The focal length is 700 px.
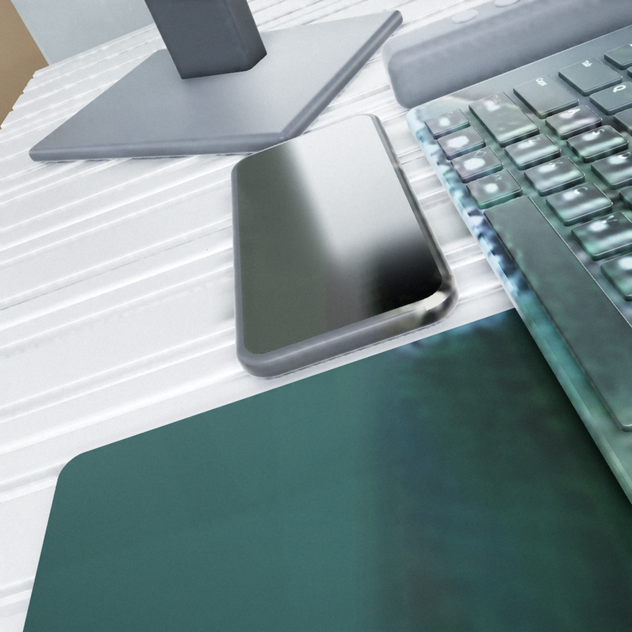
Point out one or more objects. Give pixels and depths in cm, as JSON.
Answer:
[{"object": "black phone", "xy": [310, 250], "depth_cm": 25.1}]

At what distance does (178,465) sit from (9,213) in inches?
10.50

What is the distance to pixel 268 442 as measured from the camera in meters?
0.197

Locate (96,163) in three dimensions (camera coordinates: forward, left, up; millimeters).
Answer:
(418, 132, 91)

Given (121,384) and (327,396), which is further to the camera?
(121,384)

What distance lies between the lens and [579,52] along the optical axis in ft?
0.946

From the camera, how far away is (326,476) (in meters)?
0.181

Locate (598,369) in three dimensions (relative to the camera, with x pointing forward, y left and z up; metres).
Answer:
(0.161, -0.065, -0.012)

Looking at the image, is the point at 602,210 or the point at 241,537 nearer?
the point at 241,537

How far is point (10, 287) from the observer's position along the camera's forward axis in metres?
0.332

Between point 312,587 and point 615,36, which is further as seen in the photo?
point 615,36

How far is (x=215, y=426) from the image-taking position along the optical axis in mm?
209

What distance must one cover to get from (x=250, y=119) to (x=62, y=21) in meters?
0.392

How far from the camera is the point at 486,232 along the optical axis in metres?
0.218

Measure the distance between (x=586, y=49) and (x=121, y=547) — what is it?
0.851 feet

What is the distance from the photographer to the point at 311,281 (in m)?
0.236

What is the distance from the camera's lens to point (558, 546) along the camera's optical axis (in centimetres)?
14.7

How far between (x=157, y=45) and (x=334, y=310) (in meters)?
0.446
